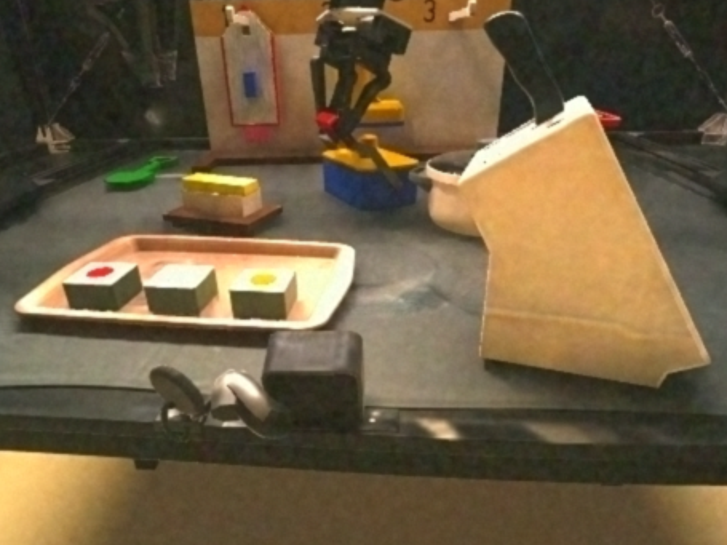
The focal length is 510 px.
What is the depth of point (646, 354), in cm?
25.0
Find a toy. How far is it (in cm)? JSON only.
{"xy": [361, 184], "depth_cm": 54.4}
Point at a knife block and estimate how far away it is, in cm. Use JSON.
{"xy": [561, 173], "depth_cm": 22.8}
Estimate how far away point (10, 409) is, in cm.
26.2
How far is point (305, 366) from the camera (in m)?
0.223
